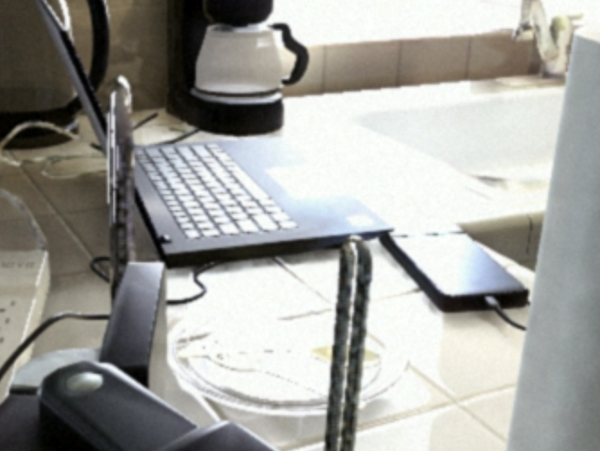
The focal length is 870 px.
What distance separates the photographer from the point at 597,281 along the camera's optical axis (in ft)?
1.051

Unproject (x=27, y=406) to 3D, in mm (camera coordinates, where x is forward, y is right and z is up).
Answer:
(111, -36, -24)

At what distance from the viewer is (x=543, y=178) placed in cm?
109.8

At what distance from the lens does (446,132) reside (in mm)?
1484

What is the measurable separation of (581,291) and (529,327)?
0.043 meters

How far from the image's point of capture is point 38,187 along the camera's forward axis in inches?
38.69

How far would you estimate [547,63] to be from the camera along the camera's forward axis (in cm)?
163.5

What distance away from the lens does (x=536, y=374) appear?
35.6 cm

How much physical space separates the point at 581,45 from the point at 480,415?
33.9cm

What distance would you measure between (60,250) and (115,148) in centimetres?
65.1

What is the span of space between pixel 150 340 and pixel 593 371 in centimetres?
24.6

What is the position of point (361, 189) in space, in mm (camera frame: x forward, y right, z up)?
(1027, 71, 42)

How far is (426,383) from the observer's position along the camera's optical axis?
2.074 ft

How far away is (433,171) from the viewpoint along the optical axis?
1.106 m
